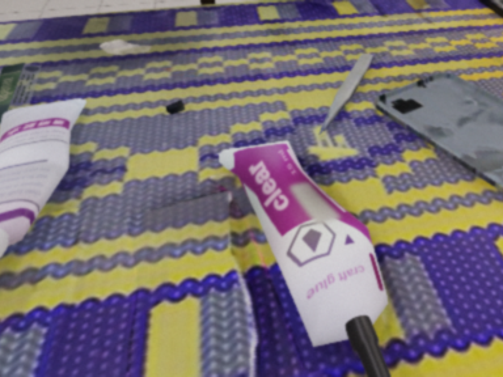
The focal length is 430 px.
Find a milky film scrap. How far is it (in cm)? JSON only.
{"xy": [121, 49], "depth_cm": 34.9}
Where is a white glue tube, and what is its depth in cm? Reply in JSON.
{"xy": [20, 165], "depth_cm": 22.0}
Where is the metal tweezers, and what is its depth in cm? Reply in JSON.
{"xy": [359, 72], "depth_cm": 32.1}
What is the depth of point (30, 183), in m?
0.209
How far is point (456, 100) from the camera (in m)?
0.298
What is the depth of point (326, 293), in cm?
16.8
